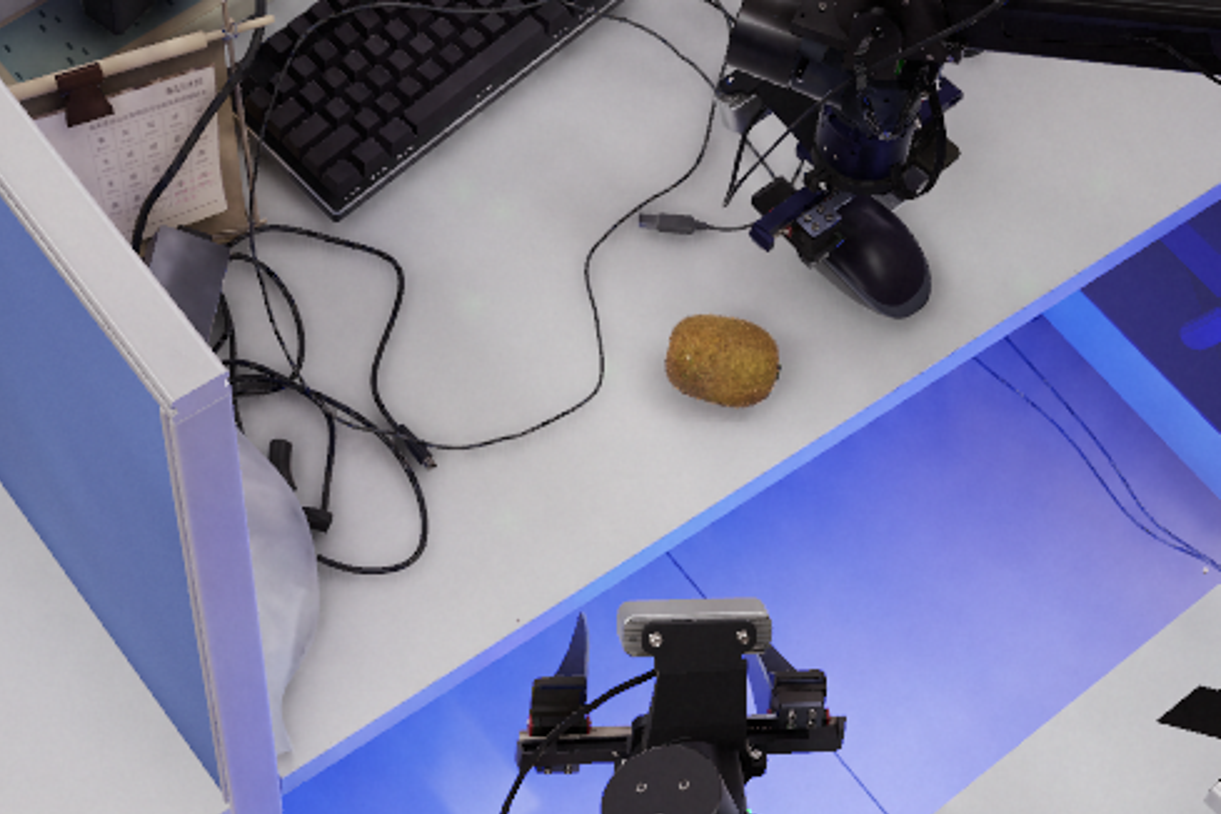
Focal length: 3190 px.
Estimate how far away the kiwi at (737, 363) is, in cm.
197.6
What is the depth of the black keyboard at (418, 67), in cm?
219.9
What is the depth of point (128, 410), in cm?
156.2
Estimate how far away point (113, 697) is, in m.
1.92
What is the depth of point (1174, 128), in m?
2.12
